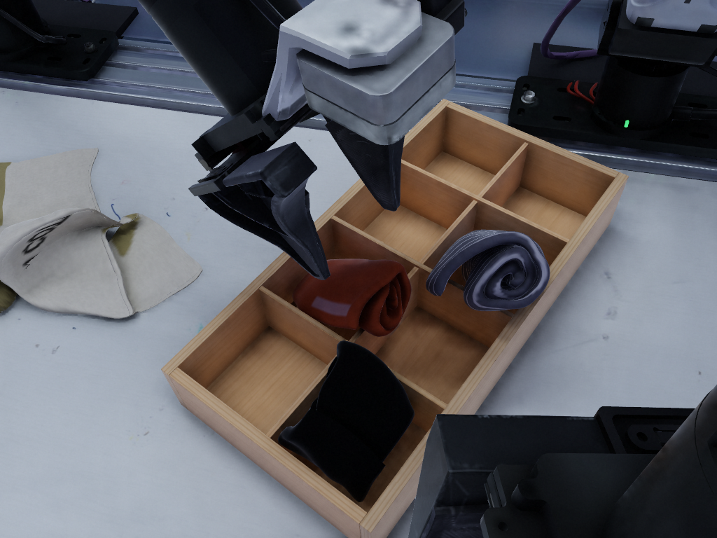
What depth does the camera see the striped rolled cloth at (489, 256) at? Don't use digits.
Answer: four hundred one millimetres
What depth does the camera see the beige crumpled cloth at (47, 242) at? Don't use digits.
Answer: four hundred ninety-three millimetres
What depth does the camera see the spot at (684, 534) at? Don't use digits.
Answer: one hundred twenty-four millimetres
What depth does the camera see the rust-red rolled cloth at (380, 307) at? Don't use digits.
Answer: three hundred eighty-seven millimetres
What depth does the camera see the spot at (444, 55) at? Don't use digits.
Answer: two hundred twenty-two millimetres
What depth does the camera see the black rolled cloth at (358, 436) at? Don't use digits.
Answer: three hundred forty-nine millimetres
